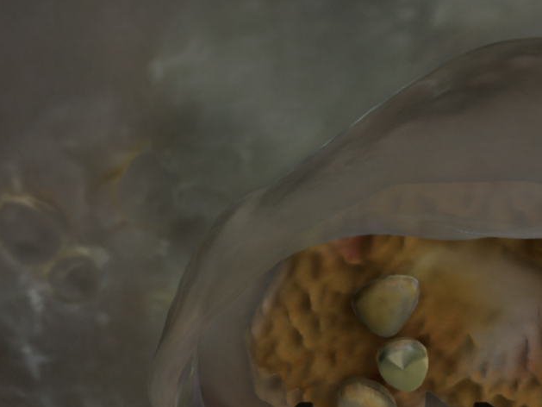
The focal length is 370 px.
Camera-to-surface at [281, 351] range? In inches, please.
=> 7.2 inches
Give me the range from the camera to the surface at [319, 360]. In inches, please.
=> 7.0 inches
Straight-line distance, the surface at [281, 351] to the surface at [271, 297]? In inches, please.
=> 0.9 inches
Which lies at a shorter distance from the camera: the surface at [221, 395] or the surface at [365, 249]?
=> the surface at [365, 249]
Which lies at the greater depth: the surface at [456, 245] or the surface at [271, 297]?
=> the surface at [271, 297]
